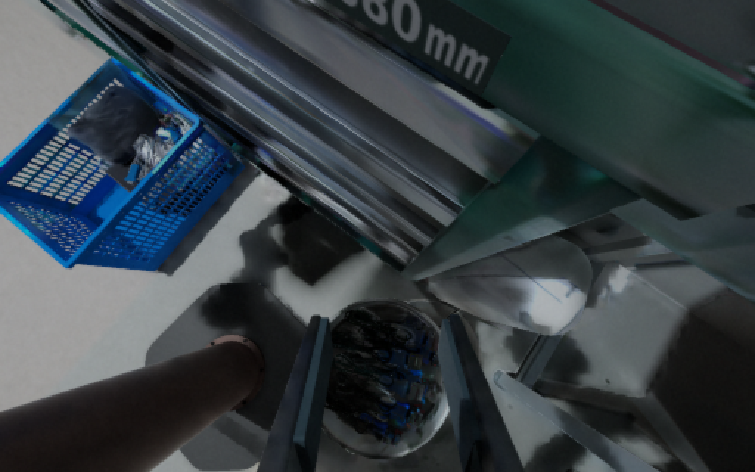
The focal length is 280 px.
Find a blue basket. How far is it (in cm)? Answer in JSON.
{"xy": [111, 210], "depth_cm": 97.0}
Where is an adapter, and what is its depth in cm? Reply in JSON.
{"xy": [398, 360], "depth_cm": 55.1}
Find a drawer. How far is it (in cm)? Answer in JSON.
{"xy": [347, 145], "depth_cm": 23.8}
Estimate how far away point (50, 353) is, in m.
0.88
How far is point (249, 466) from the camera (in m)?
0.81
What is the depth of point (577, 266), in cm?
51.5
